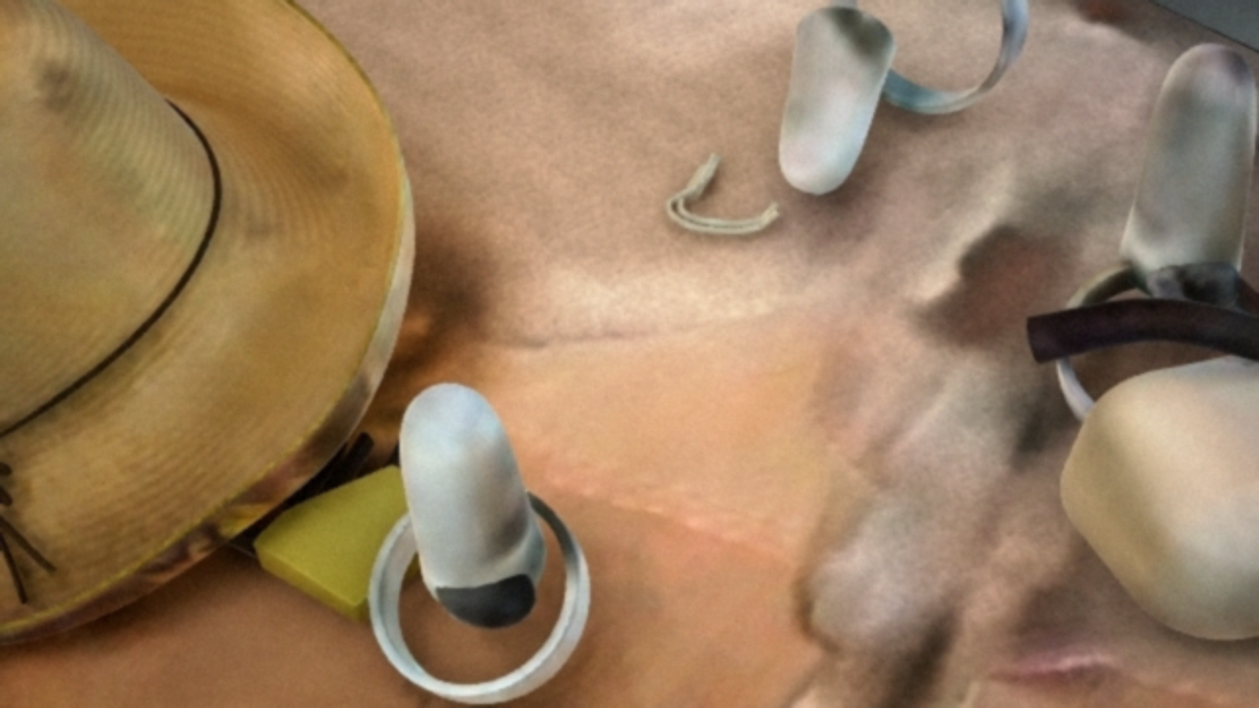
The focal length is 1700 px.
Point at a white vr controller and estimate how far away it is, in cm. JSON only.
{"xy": [447, 480], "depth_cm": 49.5}
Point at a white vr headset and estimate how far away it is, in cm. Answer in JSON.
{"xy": [1157, 490], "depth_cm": 51.6}
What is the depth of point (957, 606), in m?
0.58
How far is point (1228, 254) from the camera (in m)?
0.60
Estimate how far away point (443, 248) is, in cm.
70.6
